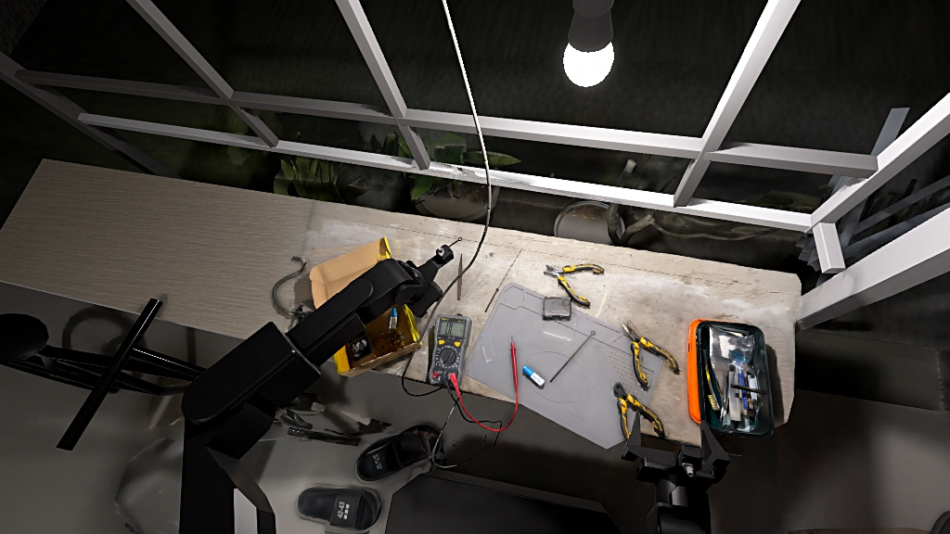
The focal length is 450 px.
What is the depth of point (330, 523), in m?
1.342
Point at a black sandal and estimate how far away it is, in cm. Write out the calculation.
Location: (353, 512)
Opposite edges: (297, 506), (381, 511)
Span in pixels = √((381 − 297)² + (511 − 506)²) = 84 px
Actual span ≈ 27.7 cm
Depth = focal length × actual span ÷ span in pixels = 450 × 27.7 ÷ 84 = 148.4 cm
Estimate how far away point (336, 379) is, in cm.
157.0
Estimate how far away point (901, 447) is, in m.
1.231
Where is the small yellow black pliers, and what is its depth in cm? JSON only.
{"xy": [574, 268], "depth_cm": 97.9}
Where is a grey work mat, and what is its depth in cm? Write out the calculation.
Location: (579, 396)
Opposite edges: (540, 414), (590, 315)
Span in pixels = √((590 − 540)² + (414 − 315)²) = 111 px
Actual span ≈ 23.0 cm
Depth = focal length × actual span ÷ span in pixels = 450 × 23.0 ÷ 111 = 93.2 cm
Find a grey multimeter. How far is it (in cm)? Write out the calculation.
Location: (454, 327)
Opposite edges: (447, 379), (455, 315)
Span in pixels = √((455 − 447)² + (379 − 315)²) = 64 px
Actual span ≈ 13.3 cm
Depth = focal length × actual span ÷ span in pixels = 450 × 13.3 ÷ 64 = 93.5 cm
